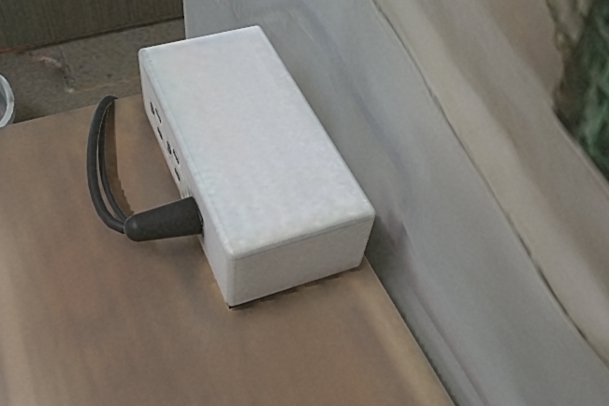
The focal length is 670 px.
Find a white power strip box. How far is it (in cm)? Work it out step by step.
Pixel: (217, 115)
Endpoints: (177, 187), (322, 127)
Span in the image = sqrt((322 - 177)^2 + (187 - 127)^2) = 157 px
Real span ≈ 7.7 cm
Distance from the camera = focal length * real span / span in the image = 670 * 7.7 / 157 = 32.9 cm
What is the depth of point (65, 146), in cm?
37.2
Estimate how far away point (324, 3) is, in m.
0.374
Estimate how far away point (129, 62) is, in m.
1.719
